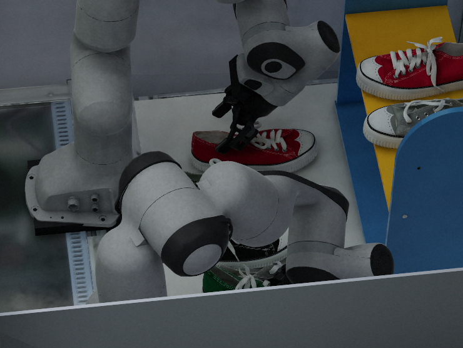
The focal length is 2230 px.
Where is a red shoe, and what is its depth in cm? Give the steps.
Location: (443, 58)
Opposite edges: (415, 42), (423, 97)
Size in the image = √((423 - 415)² + (97 - 42)²) = 56 px
Physical size ≈ 10.1 cm
Depth = focal length × physical size / size in the image = 2230 × 10.1 / 56 = 402.2 cm
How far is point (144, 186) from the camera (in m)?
3.427
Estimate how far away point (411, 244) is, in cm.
403.5
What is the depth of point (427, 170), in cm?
387.1
